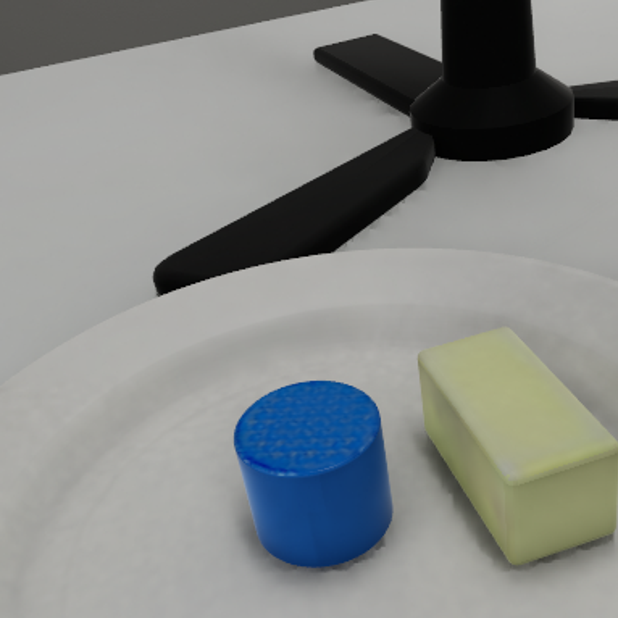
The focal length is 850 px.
(1) Which is nearer to the camera, would you say: pixel (x=551, y=137) or pixel (x=596, y=591)? Tell me briefly.
Solution: It looks like pixel (x=596, y=591) is nearer.
(2) By what amount is pixel (x=452, y=217) deeper than the blue block at (x=321, y=509)? Give it in inches. Tell me briefly.
Solution: About 4.8 inches further away.
(3) What is the distance between the camera and pixel (x=404, y=242)? Give it in inches. Tell me briefly.
Solution: Roughly 9.9 inches from the viewpoint.
(4) Is the separation between the pale yellow block at (x=476, y=397) and the camera under 3.4 inches?
Solution: No.
